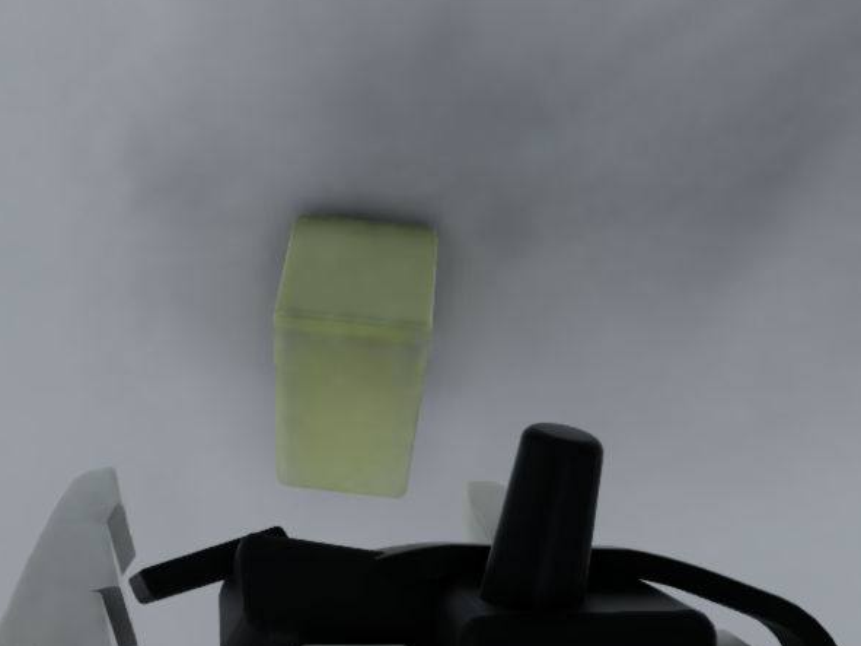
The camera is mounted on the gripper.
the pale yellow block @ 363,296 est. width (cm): 2.0
